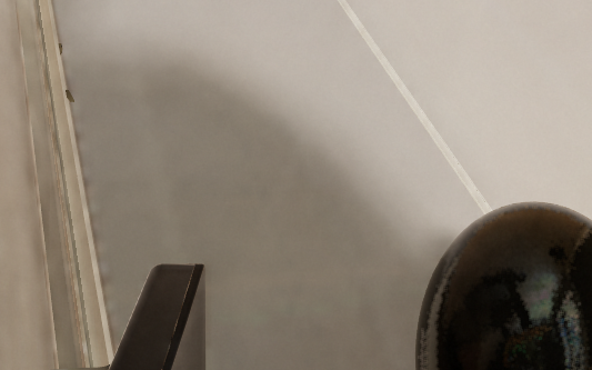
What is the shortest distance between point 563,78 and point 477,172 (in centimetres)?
7.2

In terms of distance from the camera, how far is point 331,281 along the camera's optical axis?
0.26 meters

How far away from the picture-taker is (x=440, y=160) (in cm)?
30.4

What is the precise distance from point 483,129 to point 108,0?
0.14m

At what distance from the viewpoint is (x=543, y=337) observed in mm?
141

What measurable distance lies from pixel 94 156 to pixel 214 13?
97 mm

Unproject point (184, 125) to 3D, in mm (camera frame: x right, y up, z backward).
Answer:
(-31, 17, -318)

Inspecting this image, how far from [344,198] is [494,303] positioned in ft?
0.47

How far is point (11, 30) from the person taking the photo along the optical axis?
355 millimetres

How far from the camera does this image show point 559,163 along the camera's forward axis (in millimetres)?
329

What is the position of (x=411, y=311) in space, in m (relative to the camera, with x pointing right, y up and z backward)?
(0.026, -0.028, -0.249)

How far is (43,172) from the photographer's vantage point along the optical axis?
0.978 feet

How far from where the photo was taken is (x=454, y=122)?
1.143 feet

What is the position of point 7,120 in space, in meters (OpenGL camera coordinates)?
(-0.078, 0.017, -0.307)

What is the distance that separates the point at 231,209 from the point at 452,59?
0.441ft

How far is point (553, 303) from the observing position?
144 mm

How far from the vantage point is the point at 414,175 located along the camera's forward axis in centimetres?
29.8
